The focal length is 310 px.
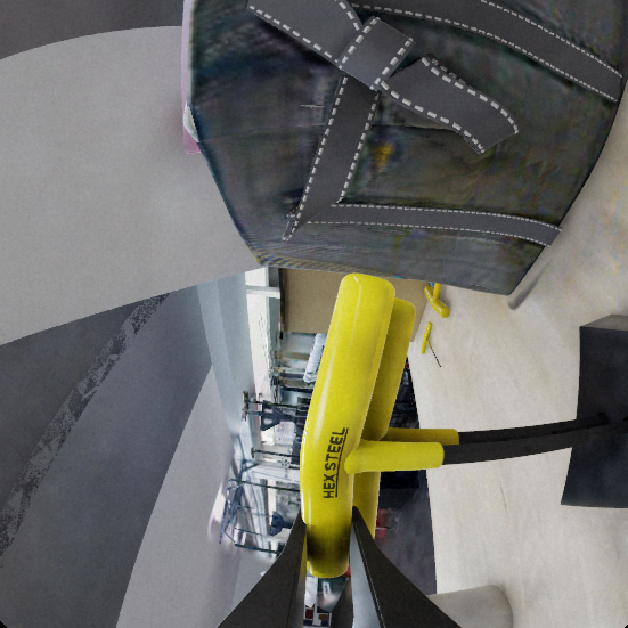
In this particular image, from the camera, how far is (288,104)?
11.5 cm

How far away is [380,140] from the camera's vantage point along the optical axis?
144mm

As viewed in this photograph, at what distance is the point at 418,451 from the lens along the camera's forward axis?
101 millimetres

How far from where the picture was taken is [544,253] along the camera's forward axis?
0.263 meters

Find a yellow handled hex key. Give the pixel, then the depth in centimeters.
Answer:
(356, 328), 9.5 centimeters

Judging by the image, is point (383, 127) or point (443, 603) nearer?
point (383, 127)

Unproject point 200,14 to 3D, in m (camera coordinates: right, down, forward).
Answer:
(-0.054, -0.137, 0.088)

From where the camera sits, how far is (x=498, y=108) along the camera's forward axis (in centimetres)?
9.0

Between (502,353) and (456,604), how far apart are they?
0.303 metres

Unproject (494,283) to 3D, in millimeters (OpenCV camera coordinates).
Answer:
(208, -34, 315)

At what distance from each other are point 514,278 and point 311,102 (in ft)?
1.000

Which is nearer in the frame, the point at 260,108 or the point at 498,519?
the point at 260,108

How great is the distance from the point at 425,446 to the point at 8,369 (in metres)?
2.032

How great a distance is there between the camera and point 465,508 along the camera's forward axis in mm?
346

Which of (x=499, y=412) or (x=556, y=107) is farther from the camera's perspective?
(x=499, y=412)

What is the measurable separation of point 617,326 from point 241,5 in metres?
0.282

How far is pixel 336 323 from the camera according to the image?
0.320 ft

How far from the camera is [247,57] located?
100 millimetres
